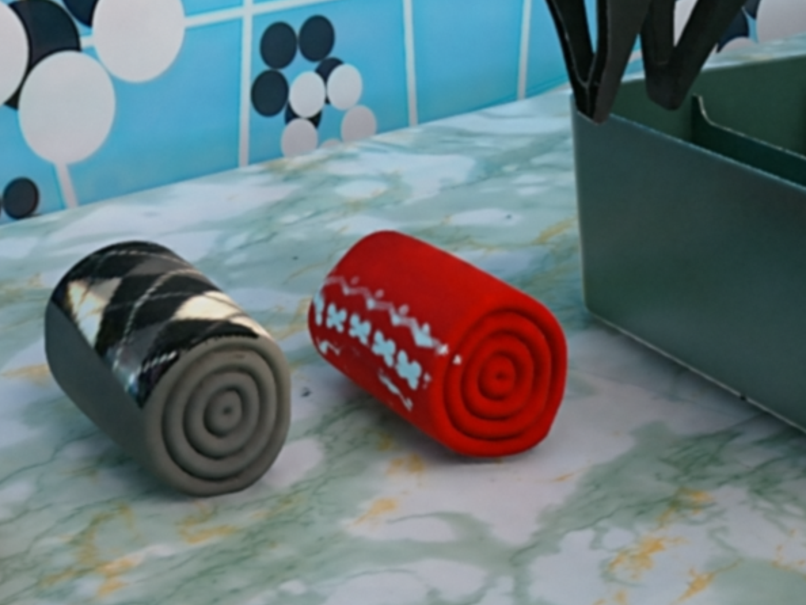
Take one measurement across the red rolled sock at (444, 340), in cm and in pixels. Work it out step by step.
Physical span ≈ 5.4 cm
Opposite edges: (400, 414), (486, 272)
Span in the image = √((486 − 400)² + (414 − 272)²) = 166 px
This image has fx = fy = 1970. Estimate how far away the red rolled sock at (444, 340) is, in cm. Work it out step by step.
Distance from the camera = focal length × physical span ÷ span in the image = 1970 × 5.4 ÷ 166 = 64.1 cm
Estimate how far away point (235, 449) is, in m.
0.615
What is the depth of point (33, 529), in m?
0.602
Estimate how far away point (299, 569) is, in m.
0.572
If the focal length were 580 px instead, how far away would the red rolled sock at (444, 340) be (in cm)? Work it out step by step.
Distance from the camera = focal length × physical span ÷ span in the image = 580 × 5.4 ÷ 166 = 18.9 cm
